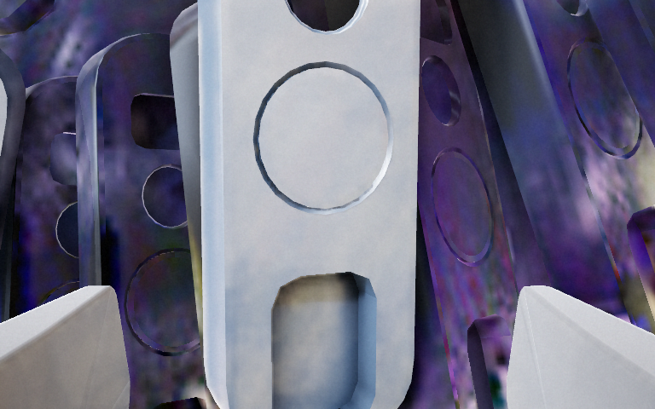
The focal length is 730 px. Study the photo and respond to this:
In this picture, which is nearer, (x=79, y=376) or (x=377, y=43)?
(x=79, y=376)

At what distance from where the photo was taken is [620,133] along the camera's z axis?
0.360 ft

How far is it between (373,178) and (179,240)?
50 mm

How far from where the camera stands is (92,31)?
0.465 ft

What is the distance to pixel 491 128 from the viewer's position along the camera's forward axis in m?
0.129

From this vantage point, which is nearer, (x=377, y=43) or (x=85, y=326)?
(x=85, y=326)

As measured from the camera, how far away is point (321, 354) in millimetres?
103

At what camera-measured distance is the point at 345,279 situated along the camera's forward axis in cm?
10.3

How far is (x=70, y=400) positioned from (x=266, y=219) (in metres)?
0.037

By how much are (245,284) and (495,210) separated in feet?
0.169

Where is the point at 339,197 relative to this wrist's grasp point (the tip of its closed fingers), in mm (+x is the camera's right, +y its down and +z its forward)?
(2, -15, 19)

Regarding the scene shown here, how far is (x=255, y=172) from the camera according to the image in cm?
9.0

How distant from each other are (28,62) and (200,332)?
68 mm

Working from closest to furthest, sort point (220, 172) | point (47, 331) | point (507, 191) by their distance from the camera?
point (47, 331) → point (220, 172) → point (507, 191)

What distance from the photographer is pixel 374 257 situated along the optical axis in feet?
0.321

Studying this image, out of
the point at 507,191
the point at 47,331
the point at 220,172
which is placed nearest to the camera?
the point at 47,331

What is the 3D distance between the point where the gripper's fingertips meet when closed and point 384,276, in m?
0.025

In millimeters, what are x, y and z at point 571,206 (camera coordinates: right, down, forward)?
(34, 0, 102)

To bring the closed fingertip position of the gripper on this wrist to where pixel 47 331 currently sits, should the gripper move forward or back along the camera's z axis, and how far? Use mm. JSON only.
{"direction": "back", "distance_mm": 21}

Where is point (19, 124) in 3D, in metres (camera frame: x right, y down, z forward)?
(-0.055, -0.014, 0.131)

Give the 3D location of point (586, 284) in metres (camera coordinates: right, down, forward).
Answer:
(0.036, 0.011, 0.103)

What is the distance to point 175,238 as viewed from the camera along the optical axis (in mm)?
132

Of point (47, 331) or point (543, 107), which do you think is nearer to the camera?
point (47, 331)

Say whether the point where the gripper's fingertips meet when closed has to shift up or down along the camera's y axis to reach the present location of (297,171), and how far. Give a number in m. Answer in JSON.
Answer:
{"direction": "up", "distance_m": 0.018}

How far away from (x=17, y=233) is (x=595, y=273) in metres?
0.100

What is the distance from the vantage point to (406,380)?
10.2 centimetres
